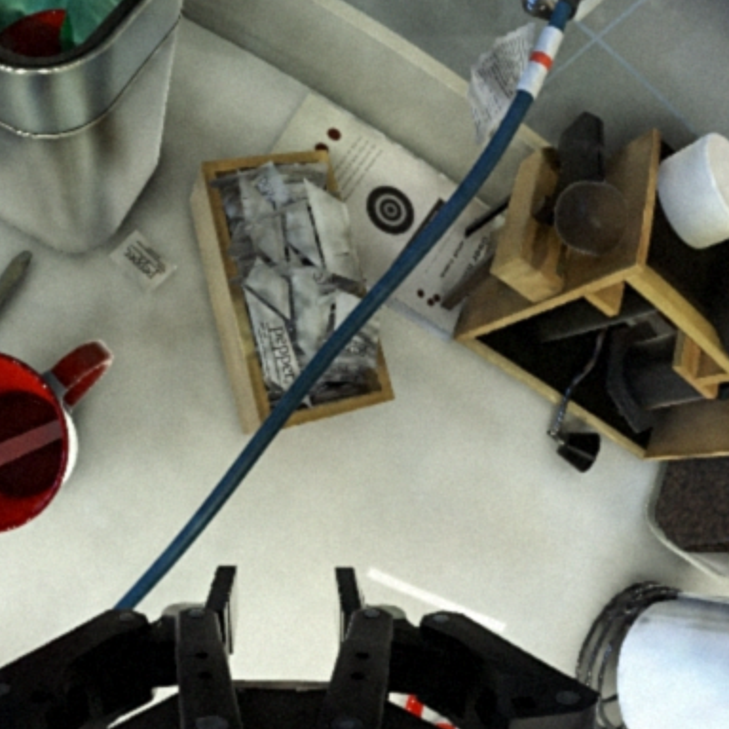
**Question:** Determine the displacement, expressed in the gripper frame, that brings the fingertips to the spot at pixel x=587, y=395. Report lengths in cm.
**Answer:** 26.7 centimetres right, 4.1 centimetres up, 28.4 centimetres forward

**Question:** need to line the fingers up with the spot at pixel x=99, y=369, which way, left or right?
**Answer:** left

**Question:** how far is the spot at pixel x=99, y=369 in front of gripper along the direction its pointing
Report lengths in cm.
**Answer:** approximately 13.4 centimetres

